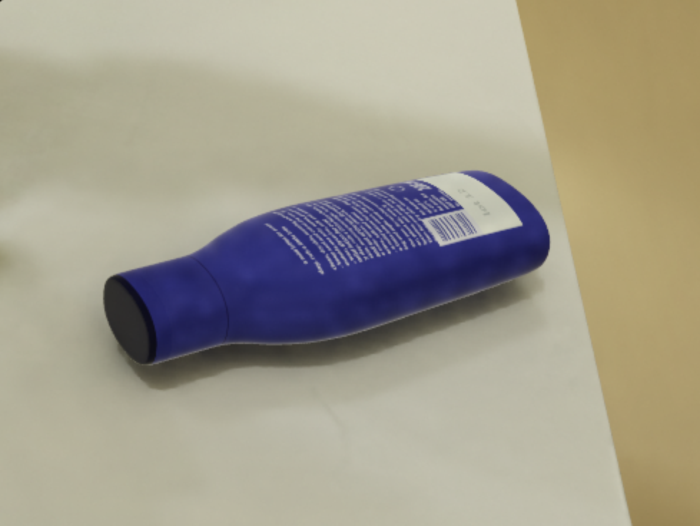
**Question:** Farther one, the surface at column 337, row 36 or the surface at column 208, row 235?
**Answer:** surface at column 337, row 36

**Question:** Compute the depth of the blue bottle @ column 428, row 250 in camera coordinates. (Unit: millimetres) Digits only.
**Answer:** 335

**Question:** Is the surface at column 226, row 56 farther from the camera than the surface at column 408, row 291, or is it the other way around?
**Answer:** surface at column 226, row 56

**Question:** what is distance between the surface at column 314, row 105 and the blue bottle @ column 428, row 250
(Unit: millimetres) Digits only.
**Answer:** 136

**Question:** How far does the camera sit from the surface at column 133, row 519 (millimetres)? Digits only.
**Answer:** 268

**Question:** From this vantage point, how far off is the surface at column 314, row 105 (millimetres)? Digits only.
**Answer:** 448

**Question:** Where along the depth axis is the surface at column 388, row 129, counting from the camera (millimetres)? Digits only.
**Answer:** 449

